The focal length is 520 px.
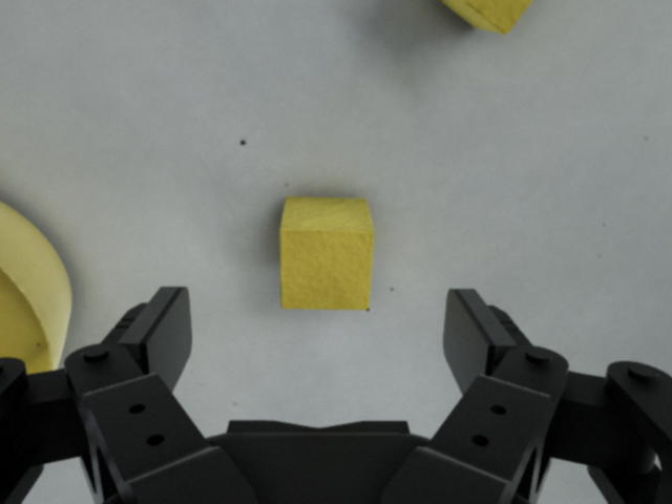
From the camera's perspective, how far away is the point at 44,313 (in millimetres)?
188

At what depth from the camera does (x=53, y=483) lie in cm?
28.8

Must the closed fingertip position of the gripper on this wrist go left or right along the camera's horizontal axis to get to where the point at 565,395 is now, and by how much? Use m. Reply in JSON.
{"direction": "right", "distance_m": 0.051}

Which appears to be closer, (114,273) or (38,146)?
(38,146)

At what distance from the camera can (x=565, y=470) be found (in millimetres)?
298

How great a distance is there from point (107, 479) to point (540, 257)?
20.2 centimetres

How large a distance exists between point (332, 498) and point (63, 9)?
191 millimetres

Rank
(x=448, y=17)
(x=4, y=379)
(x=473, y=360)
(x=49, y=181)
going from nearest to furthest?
(x=4, y=379)
(x=473, y=360)
(x=448, y=17)
(x=49, y=181)

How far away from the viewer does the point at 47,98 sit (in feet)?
0.647

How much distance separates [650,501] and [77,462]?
0.281 metres

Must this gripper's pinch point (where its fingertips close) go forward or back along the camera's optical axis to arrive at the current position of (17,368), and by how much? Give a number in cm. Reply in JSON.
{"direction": "back", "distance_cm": 5.5}

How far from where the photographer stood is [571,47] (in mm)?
197

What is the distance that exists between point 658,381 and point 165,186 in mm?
183

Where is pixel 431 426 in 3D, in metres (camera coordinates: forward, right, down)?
(0.279, 0.051, 0.094)

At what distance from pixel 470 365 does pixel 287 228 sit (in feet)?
0.282

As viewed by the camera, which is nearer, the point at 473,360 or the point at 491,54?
the point at 473,360

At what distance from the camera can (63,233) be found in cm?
22.2

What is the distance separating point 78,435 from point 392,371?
179 mm

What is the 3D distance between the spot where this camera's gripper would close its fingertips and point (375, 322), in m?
0.097

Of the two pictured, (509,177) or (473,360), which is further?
(509,177)

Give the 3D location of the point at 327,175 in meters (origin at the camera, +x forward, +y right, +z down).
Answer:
(0.215, -0.004, -0.032)

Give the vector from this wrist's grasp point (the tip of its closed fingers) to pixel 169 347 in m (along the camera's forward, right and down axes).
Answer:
(-0.025, -0.037, 0.005)

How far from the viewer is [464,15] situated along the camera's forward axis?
0.180 metres

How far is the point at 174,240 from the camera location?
0.226 metres

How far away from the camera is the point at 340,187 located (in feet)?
0.714

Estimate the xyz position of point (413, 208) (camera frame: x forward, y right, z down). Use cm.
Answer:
(22.3, 3.3, -1.9)

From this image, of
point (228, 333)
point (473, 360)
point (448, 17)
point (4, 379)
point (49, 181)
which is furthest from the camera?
point (228, 333)
